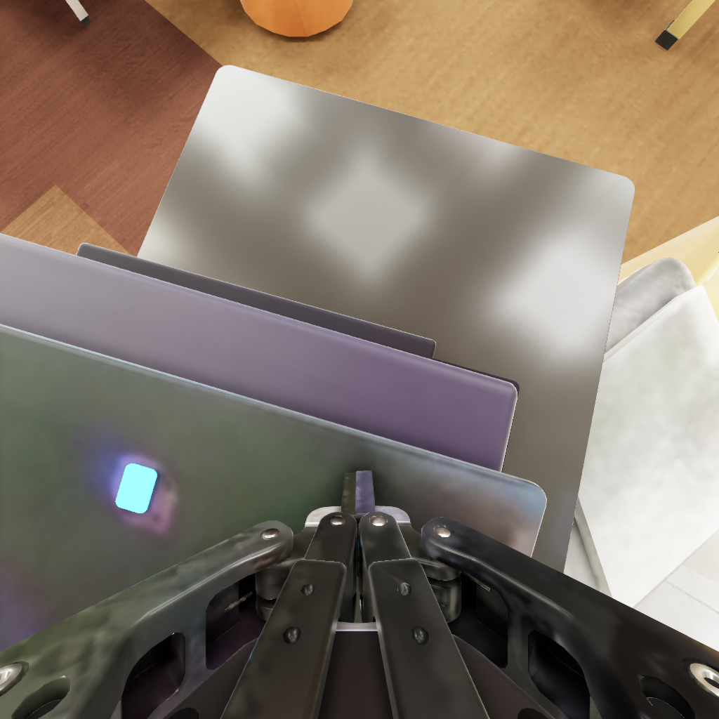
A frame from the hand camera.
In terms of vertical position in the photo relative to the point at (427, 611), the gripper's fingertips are further up.
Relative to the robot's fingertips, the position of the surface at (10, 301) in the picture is higher.
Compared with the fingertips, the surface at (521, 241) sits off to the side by 0.21 meters right.
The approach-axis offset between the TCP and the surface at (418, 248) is 0.24 meters.
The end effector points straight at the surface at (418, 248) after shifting 0.08 meters right and 0.20 meters up.
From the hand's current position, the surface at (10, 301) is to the left.
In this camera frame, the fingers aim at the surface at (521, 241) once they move up.
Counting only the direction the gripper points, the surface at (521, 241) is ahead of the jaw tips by 0.24 meters.
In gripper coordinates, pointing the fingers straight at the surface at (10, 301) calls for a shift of 0.21 meters left and 0.10 meters up.
